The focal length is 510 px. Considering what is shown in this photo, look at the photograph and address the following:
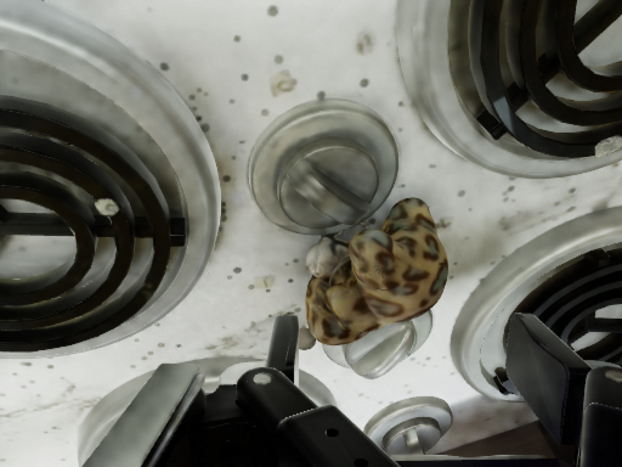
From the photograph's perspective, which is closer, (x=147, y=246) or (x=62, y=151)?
(x=62, y=151)

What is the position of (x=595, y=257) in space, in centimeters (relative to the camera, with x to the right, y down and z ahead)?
(12.3, 1.0, 21.9)

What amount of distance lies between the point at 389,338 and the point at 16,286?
149 millimetres

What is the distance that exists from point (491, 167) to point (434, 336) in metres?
0.105

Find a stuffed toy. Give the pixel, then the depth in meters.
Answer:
[402, 292], 0.163 meters

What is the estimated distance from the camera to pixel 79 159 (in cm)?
14.6

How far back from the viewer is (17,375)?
215 millimetres

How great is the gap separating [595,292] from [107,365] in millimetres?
219

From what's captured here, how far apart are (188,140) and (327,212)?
0.048 m

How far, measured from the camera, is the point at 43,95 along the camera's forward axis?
0.141m

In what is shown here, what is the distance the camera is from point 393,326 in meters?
0.225

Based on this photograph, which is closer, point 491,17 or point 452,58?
point 491,17

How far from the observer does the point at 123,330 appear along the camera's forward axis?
19.4cm

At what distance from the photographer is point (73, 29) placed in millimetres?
131

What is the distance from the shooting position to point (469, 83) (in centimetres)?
16.4

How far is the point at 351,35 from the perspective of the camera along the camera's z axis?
153mm

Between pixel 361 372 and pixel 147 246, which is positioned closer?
pixel 147 246

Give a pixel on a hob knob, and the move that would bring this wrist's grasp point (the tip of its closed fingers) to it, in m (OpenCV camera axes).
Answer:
[340,192], offset (-0.020, -0.046, -0.003)

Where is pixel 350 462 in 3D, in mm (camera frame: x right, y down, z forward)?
(6, 37, 83)
